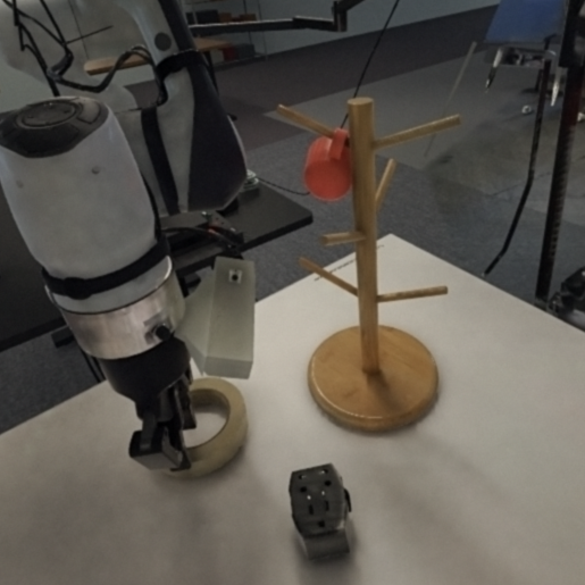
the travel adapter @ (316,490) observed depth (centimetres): 42.9
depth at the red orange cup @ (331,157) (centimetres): 41.1
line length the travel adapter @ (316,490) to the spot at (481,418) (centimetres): 21.4
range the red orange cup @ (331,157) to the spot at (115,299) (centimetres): 22.4
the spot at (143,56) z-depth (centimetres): 43.7
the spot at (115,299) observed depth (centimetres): 32.6
